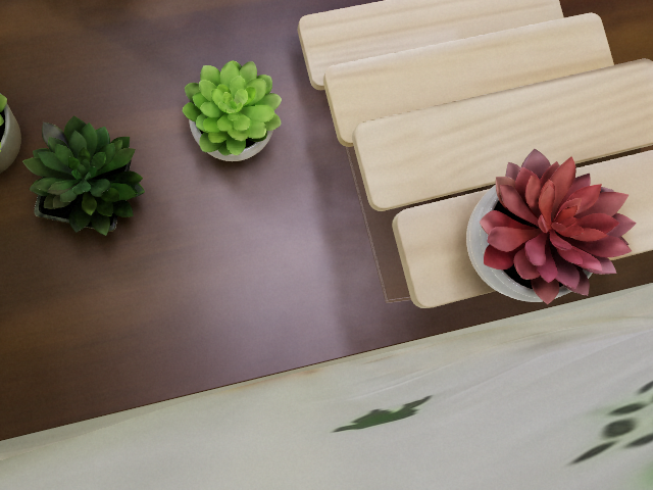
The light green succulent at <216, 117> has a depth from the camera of 0.530 m.
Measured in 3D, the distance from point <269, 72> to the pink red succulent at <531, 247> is 0.315 m.
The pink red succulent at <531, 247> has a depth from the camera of 0.340 m.
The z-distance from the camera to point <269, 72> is 0.589 m.
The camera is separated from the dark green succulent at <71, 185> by 0.509 m.
